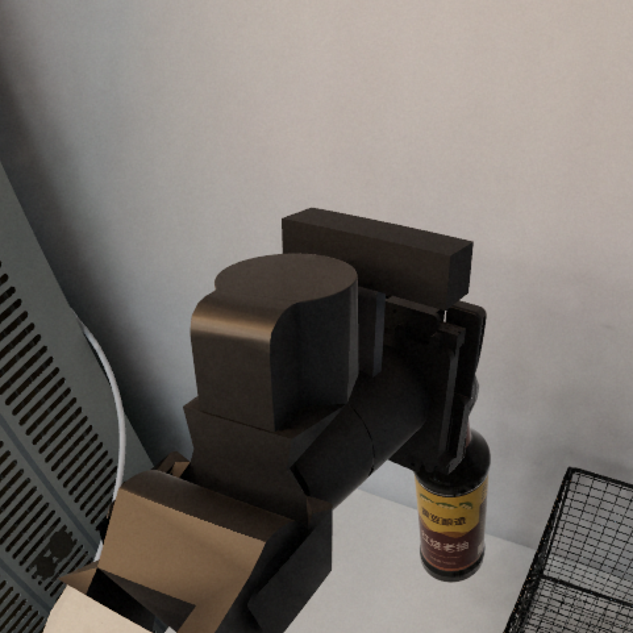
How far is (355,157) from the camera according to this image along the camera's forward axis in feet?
1.61

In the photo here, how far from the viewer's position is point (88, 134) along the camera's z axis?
24.79 inches

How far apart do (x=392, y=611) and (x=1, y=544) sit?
18.24 inches

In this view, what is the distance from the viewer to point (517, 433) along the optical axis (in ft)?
1.94

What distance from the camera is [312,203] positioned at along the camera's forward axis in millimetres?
545

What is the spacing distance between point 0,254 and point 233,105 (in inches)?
11.14

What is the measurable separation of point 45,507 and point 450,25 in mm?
687

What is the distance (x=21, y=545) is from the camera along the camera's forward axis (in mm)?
686

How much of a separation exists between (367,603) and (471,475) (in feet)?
1.03

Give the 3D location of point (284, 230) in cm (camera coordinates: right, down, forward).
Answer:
(-1.5, -4.2, 31.0)

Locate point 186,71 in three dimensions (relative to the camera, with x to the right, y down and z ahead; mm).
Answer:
(-109, -213, 514)

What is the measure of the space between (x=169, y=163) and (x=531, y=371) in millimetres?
391

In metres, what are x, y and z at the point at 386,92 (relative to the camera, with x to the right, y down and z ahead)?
(0.052, -0.162, 0.441)

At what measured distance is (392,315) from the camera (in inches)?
13.18

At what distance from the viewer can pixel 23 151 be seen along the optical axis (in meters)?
0.71

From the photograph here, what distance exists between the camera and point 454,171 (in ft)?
1.49

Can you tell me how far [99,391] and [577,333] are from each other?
550 millimetres

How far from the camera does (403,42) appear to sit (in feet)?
1.34
